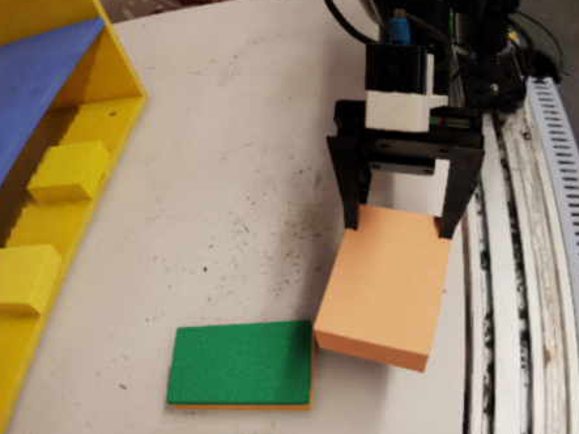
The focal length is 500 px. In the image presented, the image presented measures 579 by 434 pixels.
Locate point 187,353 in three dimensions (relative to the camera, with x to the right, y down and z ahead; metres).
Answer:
(-0.081, 0.110, 0.388)

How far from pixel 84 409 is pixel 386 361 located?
0.890 ft

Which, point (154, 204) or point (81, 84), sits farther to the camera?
point (81, 84)

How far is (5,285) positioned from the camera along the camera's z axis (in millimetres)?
451

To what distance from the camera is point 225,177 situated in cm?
53.8

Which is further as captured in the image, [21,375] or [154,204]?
[154,204]

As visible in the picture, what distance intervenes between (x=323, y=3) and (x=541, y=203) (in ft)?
1.553

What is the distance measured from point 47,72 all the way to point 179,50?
28.0 cm

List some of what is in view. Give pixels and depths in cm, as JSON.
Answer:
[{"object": "green cleaning sponge", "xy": [242, 353], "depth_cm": 38.0}, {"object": "yellow cleaning sponge", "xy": [12, 281], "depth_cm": 45.3}, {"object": "peach cleaning sponge", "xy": [361, 320], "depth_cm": 28.9}]

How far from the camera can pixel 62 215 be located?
0.537 meters

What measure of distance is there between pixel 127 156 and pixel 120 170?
0.025 m

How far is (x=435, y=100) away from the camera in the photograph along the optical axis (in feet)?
0.931

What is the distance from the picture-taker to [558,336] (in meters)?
0.363

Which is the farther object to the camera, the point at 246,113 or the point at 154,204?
the point at 246,113

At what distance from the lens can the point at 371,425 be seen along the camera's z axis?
1.138 feet

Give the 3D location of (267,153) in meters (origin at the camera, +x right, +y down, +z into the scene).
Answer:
(-0.024, -0.069, 0.548)

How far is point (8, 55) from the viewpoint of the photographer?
56.1cm

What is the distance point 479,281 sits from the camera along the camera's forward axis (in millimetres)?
403
